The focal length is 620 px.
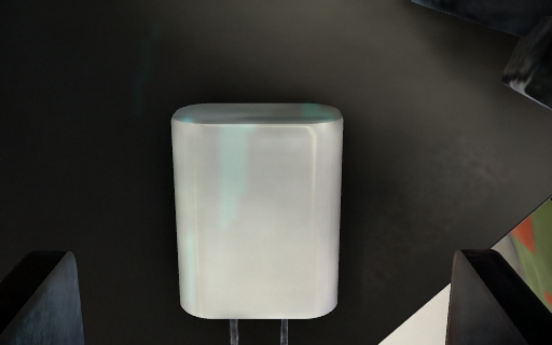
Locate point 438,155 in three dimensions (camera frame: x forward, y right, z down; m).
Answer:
(0.158, 0.041, -0.004)

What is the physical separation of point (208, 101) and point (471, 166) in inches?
2.72

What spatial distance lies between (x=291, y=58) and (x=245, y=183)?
0.117 ft

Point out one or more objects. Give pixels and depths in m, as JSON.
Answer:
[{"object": "white charger", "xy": [260, 205], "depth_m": 0.137}]

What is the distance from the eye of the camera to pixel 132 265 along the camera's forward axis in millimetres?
168

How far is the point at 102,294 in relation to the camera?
17.0 centimetres

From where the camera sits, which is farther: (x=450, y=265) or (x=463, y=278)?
(x=450, y=265)

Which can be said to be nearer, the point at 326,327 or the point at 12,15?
the point at 12,15

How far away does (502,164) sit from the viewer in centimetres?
15.9

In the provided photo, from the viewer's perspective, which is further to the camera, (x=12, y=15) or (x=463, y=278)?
(x=12, y=15)

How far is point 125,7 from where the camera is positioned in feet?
0.485

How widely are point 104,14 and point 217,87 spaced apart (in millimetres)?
32

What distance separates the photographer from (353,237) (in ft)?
0.542

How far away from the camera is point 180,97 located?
154mm

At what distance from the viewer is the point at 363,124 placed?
156 mm

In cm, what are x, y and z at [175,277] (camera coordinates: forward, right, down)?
(16.9, -2.7, 2.9)

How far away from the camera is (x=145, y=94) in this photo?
6.06 inches

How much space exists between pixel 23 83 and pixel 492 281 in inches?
4.71
